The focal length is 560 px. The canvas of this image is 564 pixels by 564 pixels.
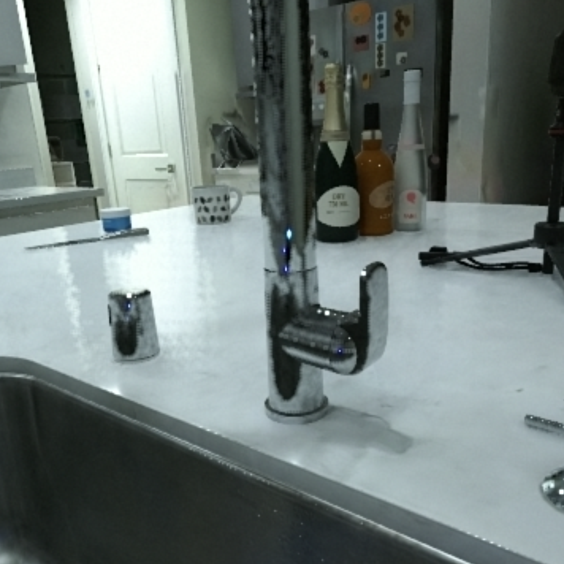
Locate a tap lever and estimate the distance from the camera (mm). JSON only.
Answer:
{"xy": [363, 325], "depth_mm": 357}

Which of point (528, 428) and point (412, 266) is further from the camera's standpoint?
point (412, 266)

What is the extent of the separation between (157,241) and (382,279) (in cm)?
92.6

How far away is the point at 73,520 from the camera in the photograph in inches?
22.28

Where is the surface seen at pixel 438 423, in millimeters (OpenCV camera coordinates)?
(113, 102, 399)

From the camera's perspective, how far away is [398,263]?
0.90 meters

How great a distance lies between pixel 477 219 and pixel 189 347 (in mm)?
912

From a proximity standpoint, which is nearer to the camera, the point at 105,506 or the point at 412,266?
the point at 105,506

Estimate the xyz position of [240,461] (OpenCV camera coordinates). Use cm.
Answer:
(-3.0, 12.8, 39.2)

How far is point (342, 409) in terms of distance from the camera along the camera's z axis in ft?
1.41

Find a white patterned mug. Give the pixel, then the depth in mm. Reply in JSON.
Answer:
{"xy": [217, 200], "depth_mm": 1399}

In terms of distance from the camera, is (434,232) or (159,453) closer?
(159,453)

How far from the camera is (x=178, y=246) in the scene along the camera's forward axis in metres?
1.15

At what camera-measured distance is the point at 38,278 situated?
0.93 m

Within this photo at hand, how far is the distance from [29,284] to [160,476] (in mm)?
555

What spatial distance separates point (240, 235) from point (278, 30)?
896 mm

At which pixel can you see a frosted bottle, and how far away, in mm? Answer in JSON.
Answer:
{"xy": [412, 184], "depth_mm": 1135}

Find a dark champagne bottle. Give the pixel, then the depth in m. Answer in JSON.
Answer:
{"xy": [335, 195], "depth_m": 1.058}

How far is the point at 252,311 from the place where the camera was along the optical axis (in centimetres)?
69.1

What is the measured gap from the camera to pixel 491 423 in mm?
395

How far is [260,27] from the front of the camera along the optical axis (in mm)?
356
